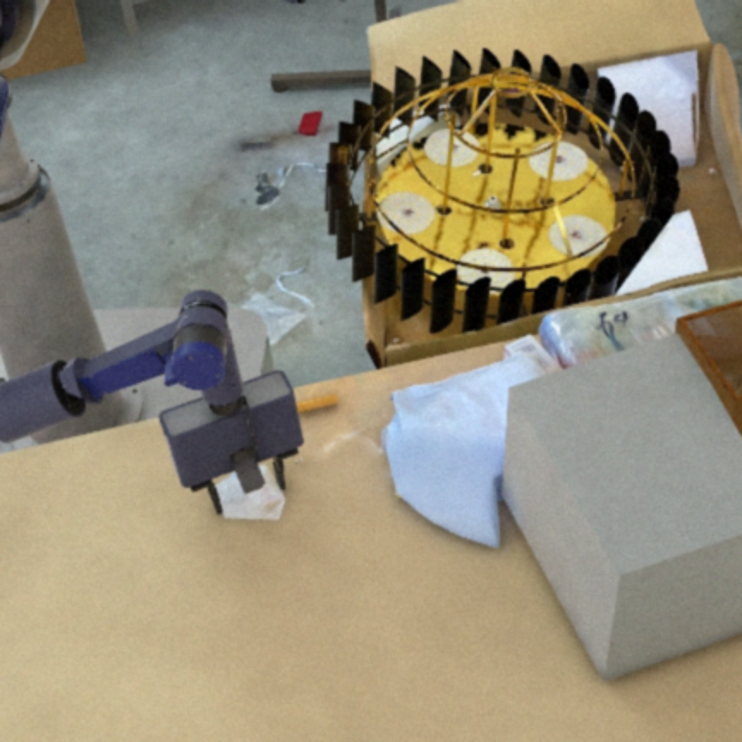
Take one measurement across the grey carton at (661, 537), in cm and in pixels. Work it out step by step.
Real span ≈ 31.9 cm
Endpoints: (569, 367), (719, 642)
Apparent span = √((719 − 569)² + (642 − 367)²) = 313 px
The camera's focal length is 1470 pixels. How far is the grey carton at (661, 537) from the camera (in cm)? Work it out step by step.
Depth = focal length × real span / apparent span = 1470 × 31.9 / 313 = 149.8 cm
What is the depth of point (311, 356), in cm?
309.4
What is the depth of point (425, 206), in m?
2.156
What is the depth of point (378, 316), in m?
2.102
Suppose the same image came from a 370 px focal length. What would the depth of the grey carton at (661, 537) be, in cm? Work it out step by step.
Depth = focal length × real span / apparent span = 370 × 31.9 / 313 = 37.7 cm
